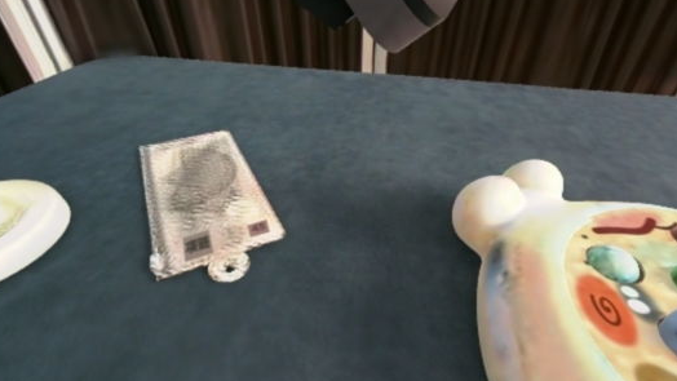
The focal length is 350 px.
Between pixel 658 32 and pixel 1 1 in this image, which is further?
pixel 1 1

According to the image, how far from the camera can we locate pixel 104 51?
0.561 m

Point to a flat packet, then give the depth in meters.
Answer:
[181,198], 0.282 meters

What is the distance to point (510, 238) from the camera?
188 millimetres

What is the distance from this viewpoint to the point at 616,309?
0.469ft

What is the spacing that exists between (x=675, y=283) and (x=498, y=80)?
1.672 ft

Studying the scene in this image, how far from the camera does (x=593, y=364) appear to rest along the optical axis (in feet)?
0.411

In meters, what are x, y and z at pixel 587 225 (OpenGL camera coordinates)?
(0.133, -0.019, -0.183)

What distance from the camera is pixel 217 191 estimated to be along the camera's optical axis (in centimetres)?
28.8

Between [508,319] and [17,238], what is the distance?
0.289 m

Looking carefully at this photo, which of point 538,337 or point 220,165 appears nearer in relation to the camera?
point 538,337

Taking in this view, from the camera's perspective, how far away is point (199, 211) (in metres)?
0.270

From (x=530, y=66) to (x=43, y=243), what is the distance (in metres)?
0.639

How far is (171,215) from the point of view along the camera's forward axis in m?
0.267

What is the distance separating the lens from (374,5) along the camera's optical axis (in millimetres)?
37

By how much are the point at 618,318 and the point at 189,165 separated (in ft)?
1.025

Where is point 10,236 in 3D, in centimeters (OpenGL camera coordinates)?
(-20.6, -3.0, -23.3)

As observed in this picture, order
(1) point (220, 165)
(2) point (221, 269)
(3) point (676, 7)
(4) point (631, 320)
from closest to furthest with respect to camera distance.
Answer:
(4) point (631, 320)
(2) point (221, 269)
(1) point (220, 165)
(3) point (676, 7)
